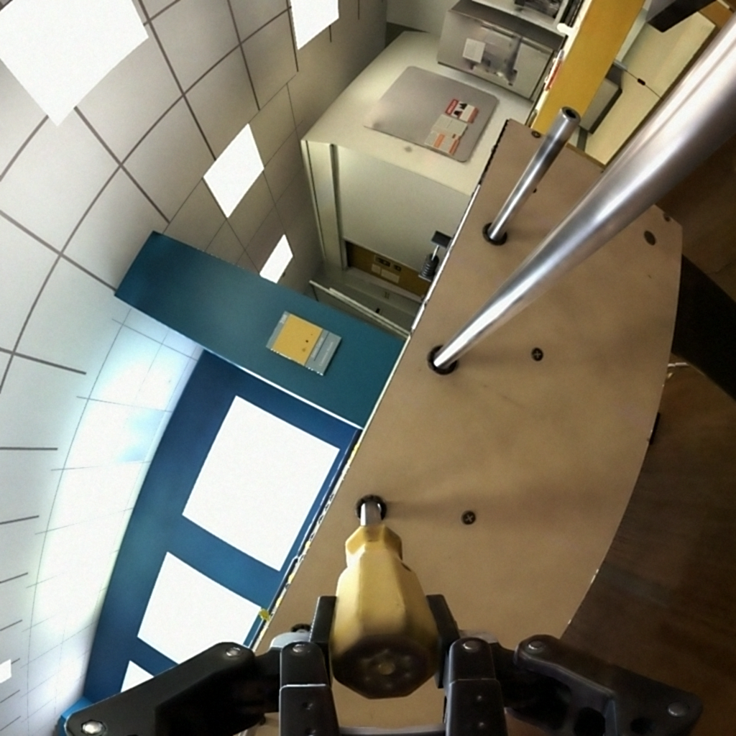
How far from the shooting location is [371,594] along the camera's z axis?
0.363 feet

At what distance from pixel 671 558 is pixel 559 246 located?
1.020 metres

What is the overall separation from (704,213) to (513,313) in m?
1.563

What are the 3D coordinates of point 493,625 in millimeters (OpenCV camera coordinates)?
(125, 257, 294)

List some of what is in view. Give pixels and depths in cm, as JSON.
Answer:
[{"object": "foosball rod", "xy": [506, 214], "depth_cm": 30.6}]

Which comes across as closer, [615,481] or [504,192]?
[615,481]

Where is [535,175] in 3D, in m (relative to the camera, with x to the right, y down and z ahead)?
(0.130, -0.150, 0.242)

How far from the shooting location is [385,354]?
2.005 meters

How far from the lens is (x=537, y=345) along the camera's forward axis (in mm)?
338

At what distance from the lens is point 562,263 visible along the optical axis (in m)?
0.112

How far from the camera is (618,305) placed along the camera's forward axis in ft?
1.139

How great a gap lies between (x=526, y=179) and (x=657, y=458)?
3.494 feet

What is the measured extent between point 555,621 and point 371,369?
1.726 metres

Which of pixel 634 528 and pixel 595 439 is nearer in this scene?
pixel 595 439

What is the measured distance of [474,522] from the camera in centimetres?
31.2

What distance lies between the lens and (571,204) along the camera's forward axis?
1.201 ft

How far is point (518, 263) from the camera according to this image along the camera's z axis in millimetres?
352

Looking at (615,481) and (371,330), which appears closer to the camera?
(615,481)
